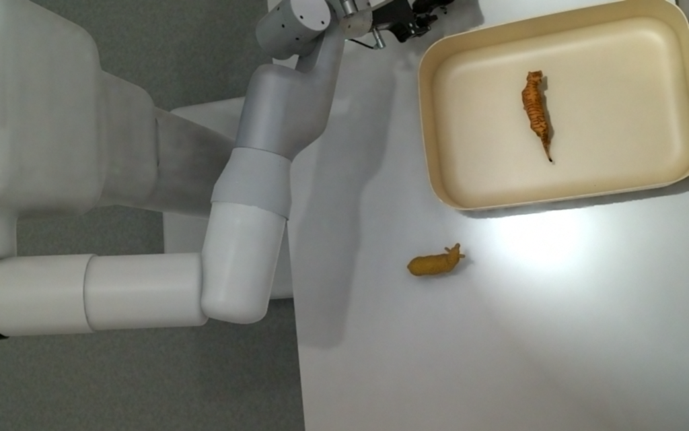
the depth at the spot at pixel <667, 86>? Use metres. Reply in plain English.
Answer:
From the lens, the spot at pixel <667, 86> is about 1.011 m away.
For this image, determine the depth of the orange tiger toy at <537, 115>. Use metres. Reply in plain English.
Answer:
Looking through the camera, the orange tiger toy at <537, 115> is about 1.015 m away.
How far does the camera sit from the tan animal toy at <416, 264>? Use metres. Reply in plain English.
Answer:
Along the camera's viewing axis, the tan animal toy at <416, 264> is 1.056 m out.
